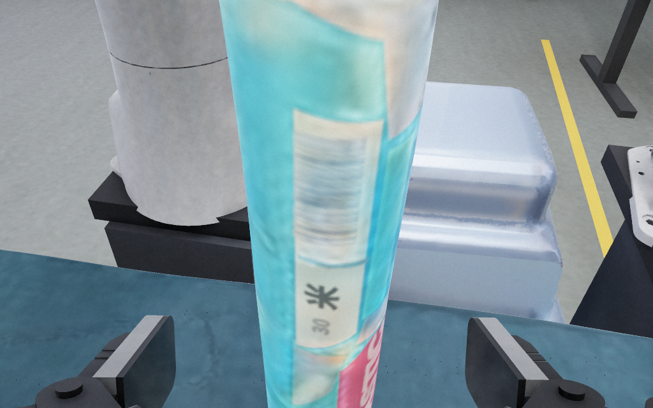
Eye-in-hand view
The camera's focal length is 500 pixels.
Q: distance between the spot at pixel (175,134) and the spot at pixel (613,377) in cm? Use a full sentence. In the real scene, the spot at pixel (175,134) and the spot at pixel (613,377) are separated by 37.1 cm, point to point.
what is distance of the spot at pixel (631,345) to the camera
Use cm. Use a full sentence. From where the picture was taken, the spot at pixel (631,345) is about 37.6 cm away.
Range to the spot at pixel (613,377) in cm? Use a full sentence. Relative to the camera, the spot at pixel (613,377) sits at a depth of 35.5 cm.
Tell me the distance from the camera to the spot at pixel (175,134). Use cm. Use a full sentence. From the lens, the spot at pixel (175,134) is about 40.0 cm away.
